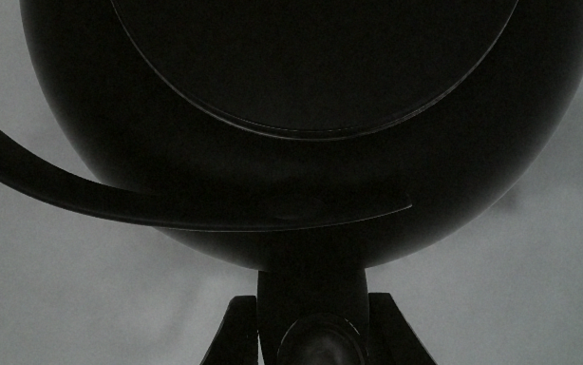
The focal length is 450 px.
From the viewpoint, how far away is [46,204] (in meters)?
0.166

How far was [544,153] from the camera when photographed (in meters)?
0.163

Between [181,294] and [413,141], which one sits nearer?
[413,141]

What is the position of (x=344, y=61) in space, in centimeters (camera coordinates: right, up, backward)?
(0.8, 1.9, -7.2)

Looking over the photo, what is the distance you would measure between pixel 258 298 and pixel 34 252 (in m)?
0.103

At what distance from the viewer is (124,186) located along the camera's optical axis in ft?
0.300

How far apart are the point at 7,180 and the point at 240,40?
0.137 ft

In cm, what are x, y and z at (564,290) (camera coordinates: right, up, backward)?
(10.0, -3.9, -16.6)

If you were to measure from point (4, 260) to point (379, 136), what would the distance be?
0.156 m

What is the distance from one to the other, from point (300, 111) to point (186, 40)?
0.071 feet

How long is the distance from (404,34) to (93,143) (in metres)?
0.061

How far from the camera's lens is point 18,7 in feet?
0.532

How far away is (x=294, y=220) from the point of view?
0.243 feet

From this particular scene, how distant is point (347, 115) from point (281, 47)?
0.015 metres

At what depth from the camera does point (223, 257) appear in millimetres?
101

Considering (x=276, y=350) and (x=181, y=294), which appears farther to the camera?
(x=181, y=294)

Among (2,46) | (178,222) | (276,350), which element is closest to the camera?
(178,222)

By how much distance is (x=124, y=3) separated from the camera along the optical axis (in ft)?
0.242

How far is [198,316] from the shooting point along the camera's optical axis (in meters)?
0.168

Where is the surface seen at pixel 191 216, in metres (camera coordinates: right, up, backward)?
(-0.016, -0.005, -0.073)

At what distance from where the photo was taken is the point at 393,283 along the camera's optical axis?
0.546ft

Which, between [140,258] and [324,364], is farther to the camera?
[140,258]

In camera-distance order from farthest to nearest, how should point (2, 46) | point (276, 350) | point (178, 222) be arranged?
point (2, 46) → point (276, 350) → point (178, 222)
